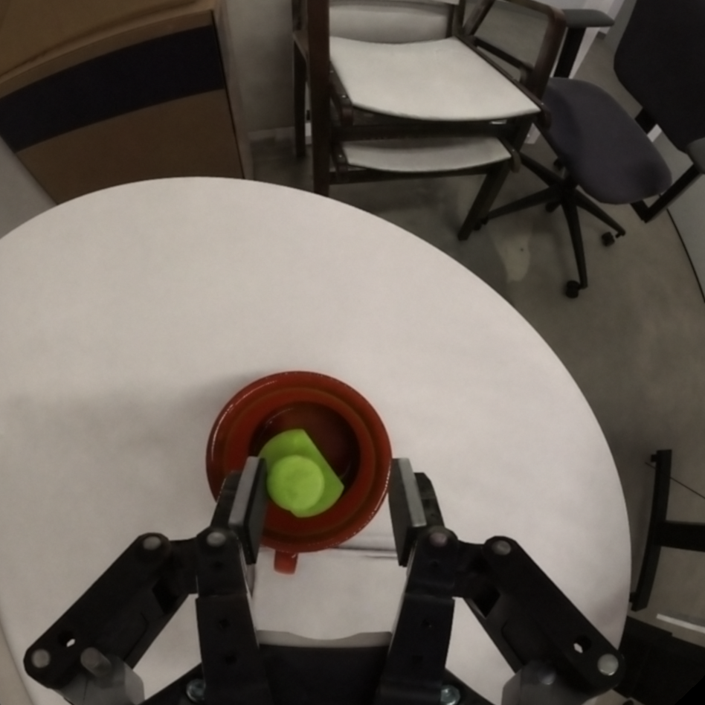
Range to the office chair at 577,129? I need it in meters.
Approximately 0.726 meters.
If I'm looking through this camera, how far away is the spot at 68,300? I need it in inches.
10.0 inches or so.
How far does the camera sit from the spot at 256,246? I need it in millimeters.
Its depth is about 282 millimeters.
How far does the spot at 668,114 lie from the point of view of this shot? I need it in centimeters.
I'd estimate 66.3 centimeters.
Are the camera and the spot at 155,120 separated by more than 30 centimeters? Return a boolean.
True
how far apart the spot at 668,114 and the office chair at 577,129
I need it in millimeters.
I get 422 millimeters.
